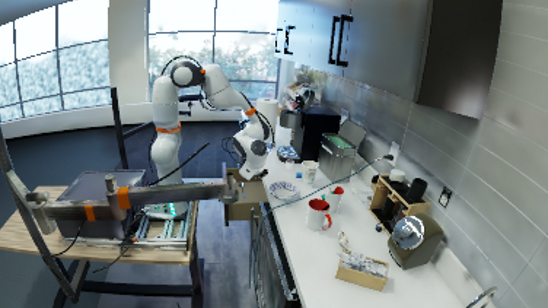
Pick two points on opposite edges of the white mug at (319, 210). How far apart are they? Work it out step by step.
Actual span ≈ 13.2 cm
Edge pixels: (319, 198), (319, 230)
Span in the image = 230 - 198 = 32 px
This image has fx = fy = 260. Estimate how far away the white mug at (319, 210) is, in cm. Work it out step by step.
Distance = focal length × actual span / span in the image = 260 × 13.2 / 32 = 107.2 cm
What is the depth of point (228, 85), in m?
0.97
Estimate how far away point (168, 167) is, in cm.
104.9
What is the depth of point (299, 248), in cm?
97.7
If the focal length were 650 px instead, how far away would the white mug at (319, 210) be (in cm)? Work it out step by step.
Distance = focal length × actual span / span in the image = 650 × 13.2 / 32 = 268.1 cm
